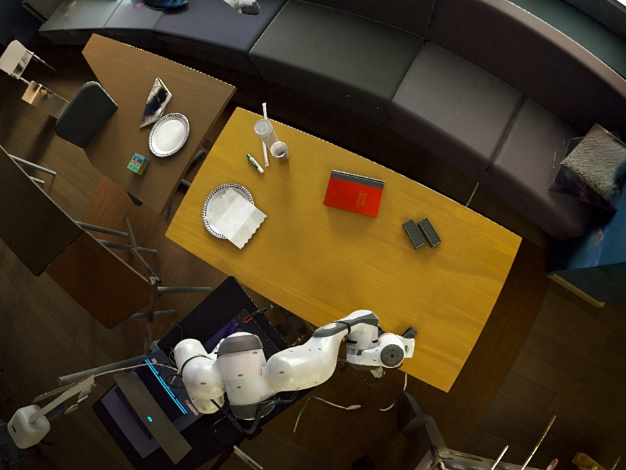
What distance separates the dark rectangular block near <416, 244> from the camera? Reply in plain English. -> Looks like 1.38 meters.
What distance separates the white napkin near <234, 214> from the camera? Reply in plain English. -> Looks like 1.55 meters.
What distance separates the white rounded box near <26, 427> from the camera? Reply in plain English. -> Looks like 0.60 meters.
